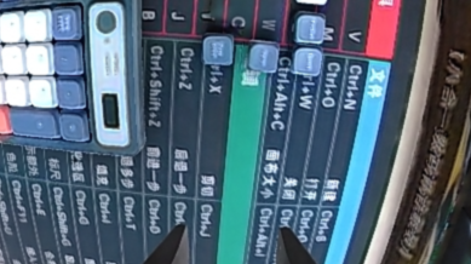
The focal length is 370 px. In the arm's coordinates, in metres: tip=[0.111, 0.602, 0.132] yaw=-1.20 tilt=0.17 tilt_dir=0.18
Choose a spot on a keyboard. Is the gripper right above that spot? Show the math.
Keyboard: pixel (72, 74)
Spot straight below the gripper: (230, 116)
Gap right in the picture ≈ -0.084 m
Gap up in the picture ≈ 0.032 m
Picture right, in the arm's axes = (cos(yaw), sin(yaw)) = (cos(-1.20), sin(-1.20)) = (0.362, -0.932)
Picture up, in the arm's axes = (-sin(yaw), cos(yaw)) = (0.932, 0.362)
Move = gap right · picture right + gap up · picture up = -0.084 · (0.362, -0.932) + 0.032 · (0.932, 0.362) = (-0.001, 0.090) m
Target = tip + move = (0.111, 0.602) + (-0.001, 0.090) = (0.110, 0.692) m
Distance to move = √((-0.001)² + 0.090²) = 0.090 m
Lined up (within 0.02 m)? 0.090 ≥ 0.02, so no
